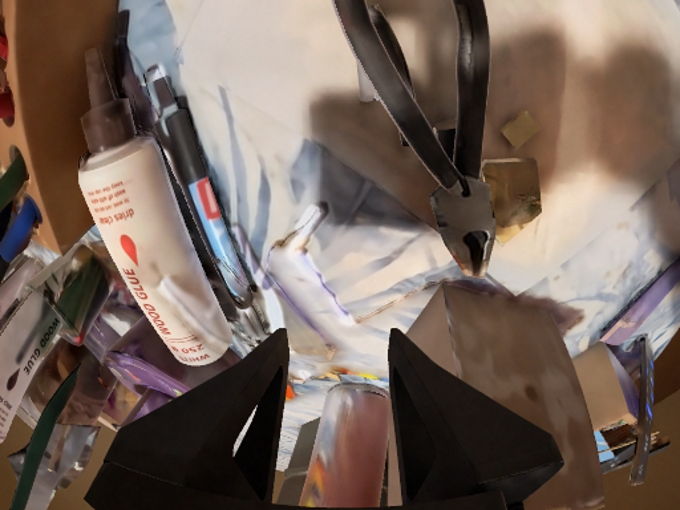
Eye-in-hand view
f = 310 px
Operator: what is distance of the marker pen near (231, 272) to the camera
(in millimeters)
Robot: 210 mm
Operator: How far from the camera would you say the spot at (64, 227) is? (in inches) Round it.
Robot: 6 in
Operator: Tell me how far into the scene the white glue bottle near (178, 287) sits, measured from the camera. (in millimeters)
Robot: 188 mm
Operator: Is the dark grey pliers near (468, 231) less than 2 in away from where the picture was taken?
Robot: No
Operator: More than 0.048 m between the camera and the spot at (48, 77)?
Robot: Yes
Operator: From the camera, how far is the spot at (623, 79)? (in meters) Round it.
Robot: 0.10 m
